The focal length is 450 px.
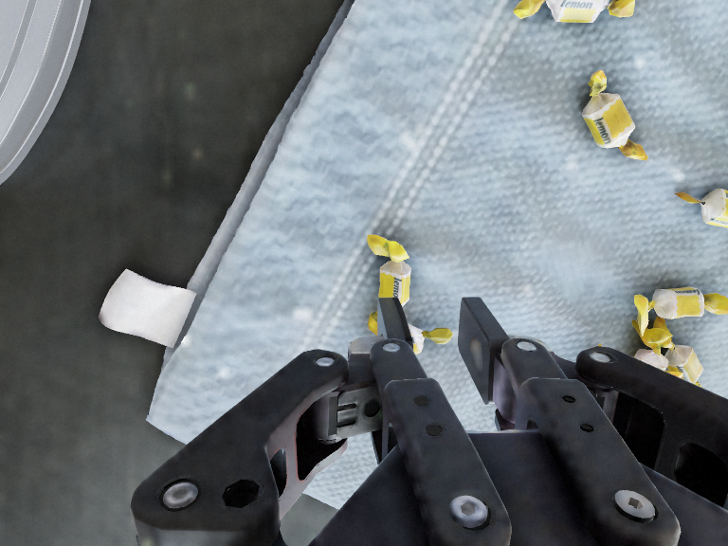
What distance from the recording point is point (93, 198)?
0.218m

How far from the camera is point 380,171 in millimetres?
215

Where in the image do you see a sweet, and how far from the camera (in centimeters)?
(665, 303), 23.3 centimeters

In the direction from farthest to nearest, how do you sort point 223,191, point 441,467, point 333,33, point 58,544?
point 58,544, point 223,191, point 333,33, point 441,467

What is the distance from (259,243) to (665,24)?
20.7 cm

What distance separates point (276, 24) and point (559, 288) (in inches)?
7.34

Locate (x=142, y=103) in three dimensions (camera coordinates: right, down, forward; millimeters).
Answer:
(-100, -77, 206)

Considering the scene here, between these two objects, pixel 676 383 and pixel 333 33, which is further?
pixel 333 33

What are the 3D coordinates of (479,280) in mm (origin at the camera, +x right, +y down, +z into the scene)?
(59, 4, 232)

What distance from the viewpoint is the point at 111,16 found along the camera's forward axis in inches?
7.63

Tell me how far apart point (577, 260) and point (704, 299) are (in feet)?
0.237

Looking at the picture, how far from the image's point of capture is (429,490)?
0.231 feet

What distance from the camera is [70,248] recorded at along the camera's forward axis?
0.226m

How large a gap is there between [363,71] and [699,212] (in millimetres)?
180

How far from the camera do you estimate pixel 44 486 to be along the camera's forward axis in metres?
0.273

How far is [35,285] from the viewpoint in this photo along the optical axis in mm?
231

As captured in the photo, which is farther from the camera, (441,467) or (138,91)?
(138,91)

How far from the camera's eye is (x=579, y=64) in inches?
8.02
